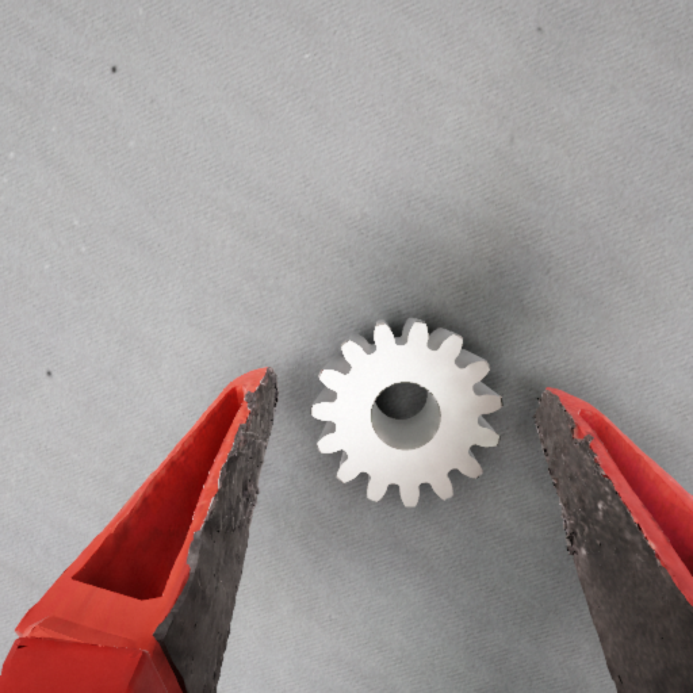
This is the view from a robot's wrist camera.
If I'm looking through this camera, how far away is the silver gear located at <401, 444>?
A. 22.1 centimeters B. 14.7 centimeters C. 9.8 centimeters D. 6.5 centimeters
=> C
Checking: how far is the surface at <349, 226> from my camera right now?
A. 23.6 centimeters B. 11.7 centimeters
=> B
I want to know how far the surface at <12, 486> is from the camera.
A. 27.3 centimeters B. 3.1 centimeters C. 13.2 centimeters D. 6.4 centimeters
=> C
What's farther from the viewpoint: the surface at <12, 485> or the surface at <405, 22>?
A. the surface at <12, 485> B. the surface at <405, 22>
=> A
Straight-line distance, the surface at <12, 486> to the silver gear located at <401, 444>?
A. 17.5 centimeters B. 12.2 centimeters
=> B
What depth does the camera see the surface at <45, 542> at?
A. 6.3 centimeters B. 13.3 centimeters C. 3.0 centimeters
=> B
